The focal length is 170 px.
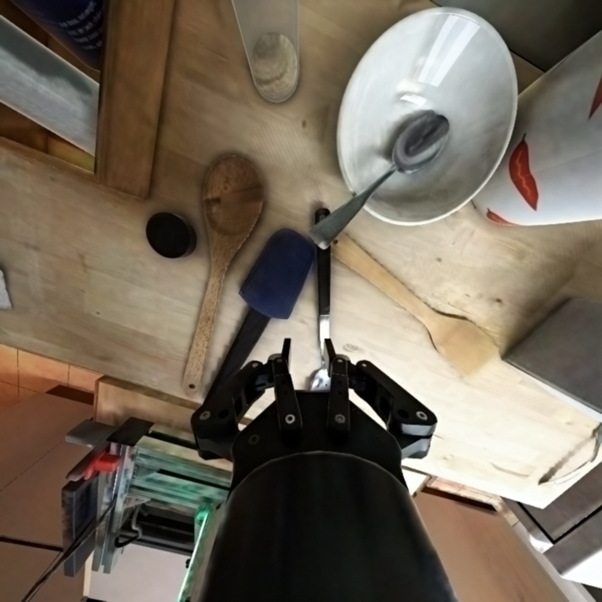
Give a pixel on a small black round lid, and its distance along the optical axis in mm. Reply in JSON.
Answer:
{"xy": [181, 237], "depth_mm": 201}

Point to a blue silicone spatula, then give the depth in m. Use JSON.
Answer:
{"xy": [268, 278], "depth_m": 0.220}

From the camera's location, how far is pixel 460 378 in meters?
0.270

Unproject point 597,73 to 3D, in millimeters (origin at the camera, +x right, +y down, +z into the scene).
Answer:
(182, -139, 107)

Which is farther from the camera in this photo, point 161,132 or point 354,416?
point 161,132

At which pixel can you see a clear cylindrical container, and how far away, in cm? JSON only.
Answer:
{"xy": [268, 69], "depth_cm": 14.5}

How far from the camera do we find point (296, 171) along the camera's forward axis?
0.196 meters

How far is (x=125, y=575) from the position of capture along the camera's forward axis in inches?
17.02

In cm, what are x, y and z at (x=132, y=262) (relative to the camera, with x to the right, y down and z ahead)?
(-21.6, -4.9, 22.3)

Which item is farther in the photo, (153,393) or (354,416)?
(153,393)

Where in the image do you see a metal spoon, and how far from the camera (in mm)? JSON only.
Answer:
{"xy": [436, 127], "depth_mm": 169}

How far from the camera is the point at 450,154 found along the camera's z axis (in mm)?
175

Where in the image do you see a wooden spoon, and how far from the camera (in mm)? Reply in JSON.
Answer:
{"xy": [243, 207], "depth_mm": 200}

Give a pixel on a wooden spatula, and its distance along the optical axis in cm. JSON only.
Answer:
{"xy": [447, 339], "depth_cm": 24.5}

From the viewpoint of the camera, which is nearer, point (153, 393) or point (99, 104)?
point (99, 104)

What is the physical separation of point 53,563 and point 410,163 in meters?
1.804

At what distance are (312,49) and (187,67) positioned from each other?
12.3 centimetres

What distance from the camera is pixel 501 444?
1.008ft

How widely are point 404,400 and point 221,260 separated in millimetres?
221

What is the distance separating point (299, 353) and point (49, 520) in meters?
1.628

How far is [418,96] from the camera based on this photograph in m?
0.164

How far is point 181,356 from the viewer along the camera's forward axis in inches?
10.22

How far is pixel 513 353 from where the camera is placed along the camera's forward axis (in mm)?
251
